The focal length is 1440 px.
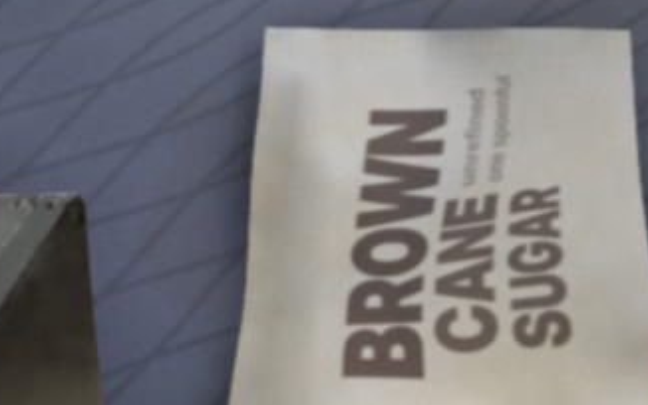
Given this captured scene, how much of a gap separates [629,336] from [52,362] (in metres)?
0.086

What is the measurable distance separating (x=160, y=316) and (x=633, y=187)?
0.059 metres

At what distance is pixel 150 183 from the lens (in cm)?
17.9

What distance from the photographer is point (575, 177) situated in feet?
0.569

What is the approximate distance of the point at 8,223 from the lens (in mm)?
96

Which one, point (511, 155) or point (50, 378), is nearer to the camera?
point (50, 378)

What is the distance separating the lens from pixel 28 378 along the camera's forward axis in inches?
3.49

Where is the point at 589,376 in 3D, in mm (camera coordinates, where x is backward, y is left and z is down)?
(-160, -30, 20)

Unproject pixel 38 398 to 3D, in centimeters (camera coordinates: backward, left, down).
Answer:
(-9.1, 1.8, 1.2)

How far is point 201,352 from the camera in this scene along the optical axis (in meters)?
0.168

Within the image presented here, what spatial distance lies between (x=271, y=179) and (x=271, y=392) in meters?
0.027

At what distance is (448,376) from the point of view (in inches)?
6.36

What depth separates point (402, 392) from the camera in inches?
6.33

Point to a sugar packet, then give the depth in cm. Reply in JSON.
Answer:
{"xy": [454, 247], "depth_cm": 17.0}

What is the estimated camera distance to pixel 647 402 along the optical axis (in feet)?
0.521

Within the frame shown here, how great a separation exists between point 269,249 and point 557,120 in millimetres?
40

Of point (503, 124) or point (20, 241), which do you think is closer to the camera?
point (20, 241)
